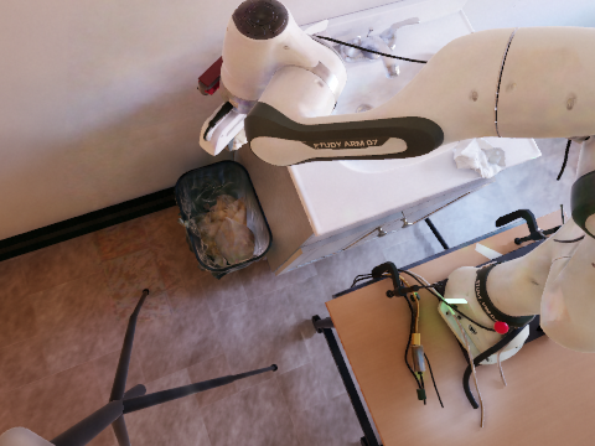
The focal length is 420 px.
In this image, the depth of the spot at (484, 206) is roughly 2.0 metres.
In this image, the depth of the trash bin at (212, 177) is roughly 1.5 metres.
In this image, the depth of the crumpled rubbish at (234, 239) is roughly 1.5 metres.
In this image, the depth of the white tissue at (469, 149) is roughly 1.0 metres.
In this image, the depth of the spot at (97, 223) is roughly 1.6 metres.
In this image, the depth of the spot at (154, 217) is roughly 1.7 metres.
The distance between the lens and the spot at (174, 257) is 1.6 metres.
